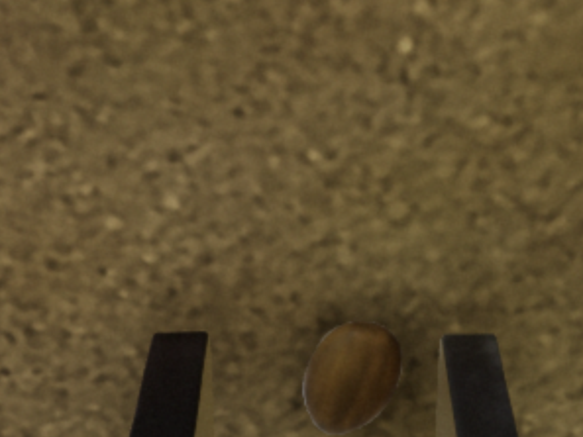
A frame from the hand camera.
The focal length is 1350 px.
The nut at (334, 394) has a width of 0.013 meters.
